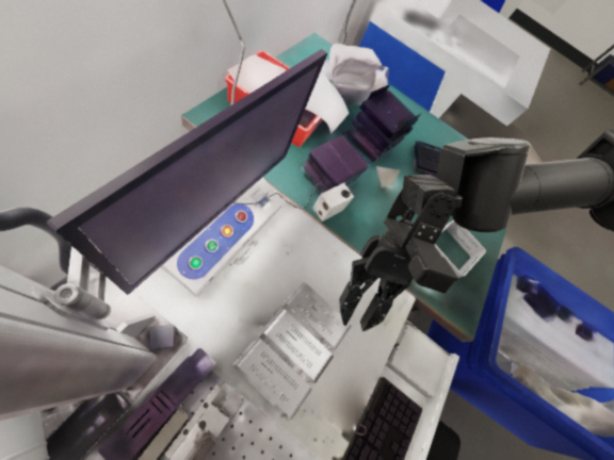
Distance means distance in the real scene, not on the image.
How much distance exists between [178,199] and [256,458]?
500mm

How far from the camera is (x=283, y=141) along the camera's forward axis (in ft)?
1.938

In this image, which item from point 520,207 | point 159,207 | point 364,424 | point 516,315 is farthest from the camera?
point 516,315

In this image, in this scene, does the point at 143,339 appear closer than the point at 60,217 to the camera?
No

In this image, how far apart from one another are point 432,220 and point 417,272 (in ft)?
0.287

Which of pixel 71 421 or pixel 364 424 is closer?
pixel 71 421

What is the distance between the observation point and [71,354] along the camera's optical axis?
0.236 metres

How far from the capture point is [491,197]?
0.396 m

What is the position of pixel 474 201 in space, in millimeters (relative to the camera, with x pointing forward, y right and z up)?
(410, 236, 41)

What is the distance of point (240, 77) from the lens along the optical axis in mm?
852

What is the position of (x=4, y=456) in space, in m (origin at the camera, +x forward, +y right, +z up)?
(0.351, -0.378, -0.282)

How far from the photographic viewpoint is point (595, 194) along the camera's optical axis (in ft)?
1.416

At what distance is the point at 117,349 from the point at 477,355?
101.3cm

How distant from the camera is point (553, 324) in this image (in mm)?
1108

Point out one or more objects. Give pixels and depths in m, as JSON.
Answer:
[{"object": "long dark purple box", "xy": [195, 370], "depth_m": 0.545}, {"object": "black computer monitor", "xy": [126, 212], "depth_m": 0.305}]

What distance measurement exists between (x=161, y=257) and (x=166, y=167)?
0.738 feet

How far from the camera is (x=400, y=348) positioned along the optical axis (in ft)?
2.522

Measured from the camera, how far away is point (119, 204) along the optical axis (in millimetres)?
287
